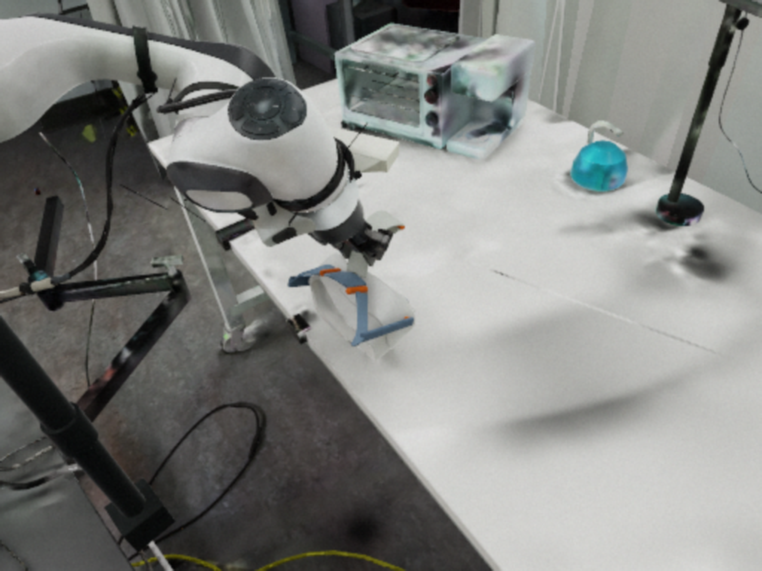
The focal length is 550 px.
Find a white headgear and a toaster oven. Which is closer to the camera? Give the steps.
White headgear: at (377, 314), depth ≈ 76.4 cm
Toaster oven: at (435, 94), depth ≈ 122.6 cm
Compare the depths: 76.4 < 122.6
Closer: white headgear
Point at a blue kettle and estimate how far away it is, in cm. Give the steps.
Pixel: (593, 167)
Edges: (589, 190), (619, 129)
Span in pixels = √((619 - 589)² + (190 - 129)²) = 68 px
Actual span ≈ 13.5 cm
Depth = focal length · actual span / span in pixels = 550 · 13.5 / 68 = 109.2 cm
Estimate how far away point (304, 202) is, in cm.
58.2
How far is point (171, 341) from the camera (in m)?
2.012
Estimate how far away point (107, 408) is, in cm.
180.7
